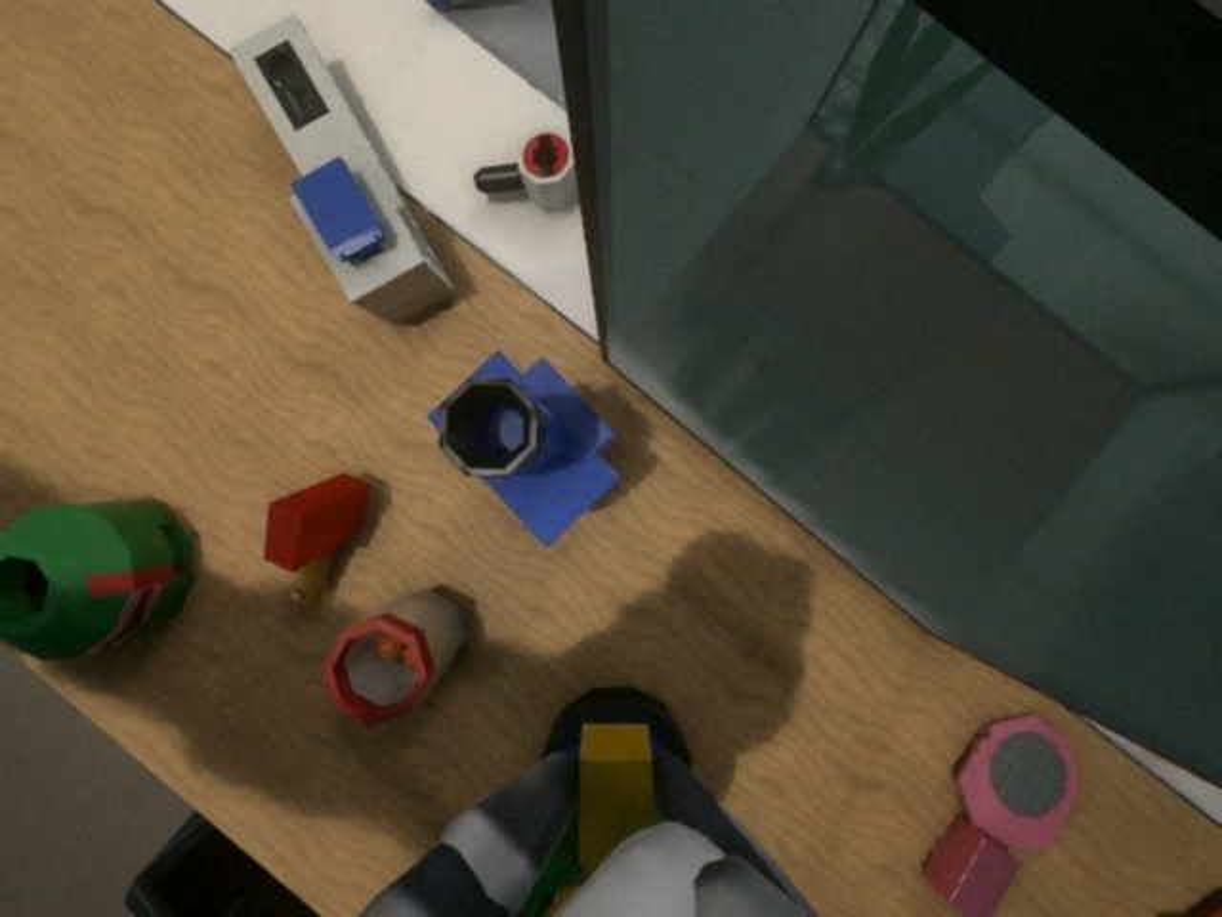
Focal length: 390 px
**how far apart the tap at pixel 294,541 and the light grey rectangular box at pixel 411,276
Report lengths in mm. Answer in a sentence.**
The vector from the tap at pixel 294,541 to the light grey rectangular box at pixel 411,276 has a length of 108 mm.

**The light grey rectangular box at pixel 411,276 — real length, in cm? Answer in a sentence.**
Lengthwise, the light grey rectangular box at pixel 411,276 comes in at around 13.3 cm.

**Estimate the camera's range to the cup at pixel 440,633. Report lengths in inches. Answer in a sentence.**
From the viewpoint of this photo, the cup at pixel 440,633 is 6.2 in away.

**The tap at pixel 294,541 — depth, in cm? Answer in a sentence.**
From the viewpoint of this photo, the tap at pixel 294,541 is 14.1 cm away.

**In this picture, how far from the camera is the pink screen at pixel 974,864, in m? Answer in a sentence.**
The depth of the pink screen at pixel 974,864 is 0.157 m.

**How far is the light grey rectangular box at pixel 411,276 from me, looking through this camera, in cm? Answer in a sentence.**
In this image, the depth of the light grey rectangular box at pixel 411,276 is roughly 15.0 cm.

